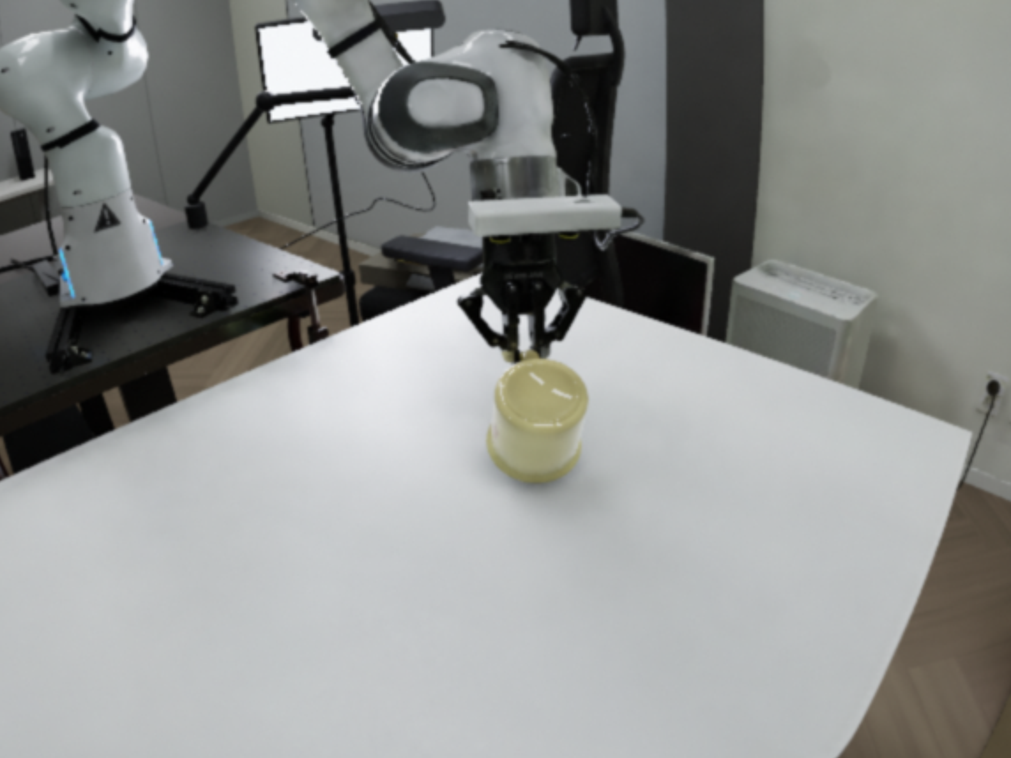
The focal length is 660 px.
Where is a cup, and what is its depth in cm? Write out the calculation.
Location: (547, 389)
Edge pixels: (527, 482), (549, 358)
Apparent size = √((549 − 527)² + (482 − 358)²) = 126 px
True size ≈ 12.2 cm
Distance from the camera = focal length × true size / apparent size = 660 × 12.2 / 126 = 63.9 cm
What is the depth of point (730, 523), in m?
0.538
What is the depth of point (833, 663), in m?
0.386
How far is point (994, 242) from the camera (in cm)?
124.7
